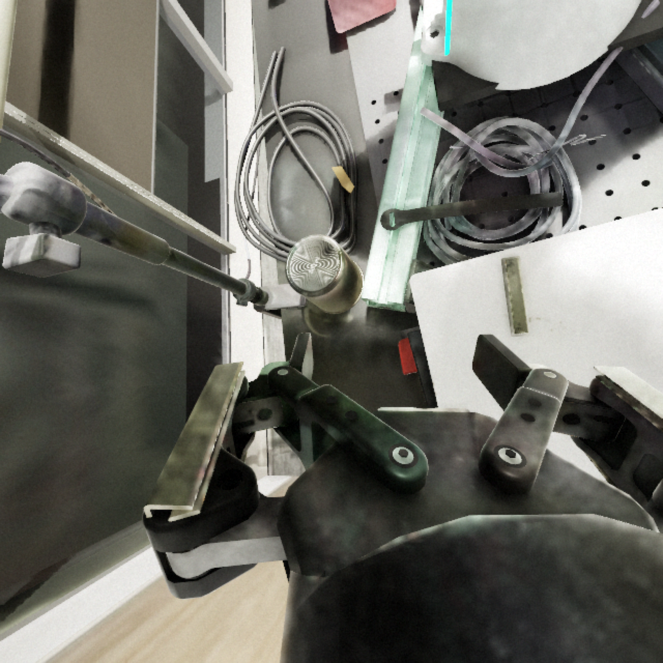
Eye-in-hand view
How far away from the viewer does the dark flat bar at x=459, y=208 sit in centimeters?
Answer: The dark flat bar at x=459, y=208 appears at a camera distance of 25.6 cm.
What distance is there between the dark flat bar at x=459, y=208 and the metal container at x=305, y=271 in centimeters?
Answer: The 3D distance between the dark flat bar at x=459, y=208 and the metal container at x=305, y=271 comes to 14.5 cm.
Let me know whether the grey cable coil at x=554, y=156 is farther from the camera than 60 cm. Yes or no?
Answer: No.
